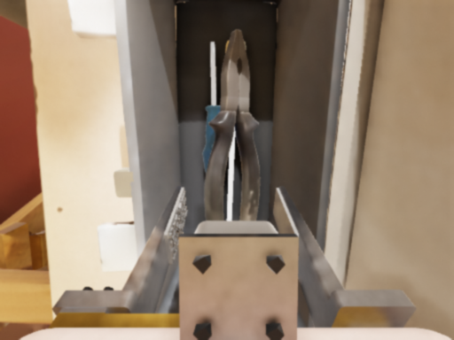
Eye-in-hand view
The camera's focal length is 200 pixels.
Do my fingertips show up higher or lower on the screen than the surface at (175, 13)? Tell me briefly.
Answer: In the frame, the fingertips appear lower than the surface at (175, 13).
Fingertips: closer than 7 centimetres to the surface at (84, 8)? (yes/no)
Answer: No
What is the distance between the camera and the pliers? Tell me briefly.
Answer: 19.3 centimetres.
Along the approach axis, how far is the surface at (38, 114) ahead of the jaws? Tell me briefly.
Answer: That'd be 9.7 centimetres.
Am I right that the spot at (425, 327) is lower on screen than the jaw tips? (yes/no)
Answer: Yes.
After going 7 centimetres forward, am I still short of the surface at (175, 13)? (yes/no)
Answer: Yes
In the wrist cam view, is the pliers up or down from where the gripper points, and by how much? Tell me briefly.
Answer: Move 5.8 centimetres up.
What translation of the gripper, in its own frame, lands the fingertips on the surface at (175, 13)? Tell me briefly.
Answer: You'd move 5.5 centimetres left, 14.3 centimetres up and 12.3 centimetres forward.
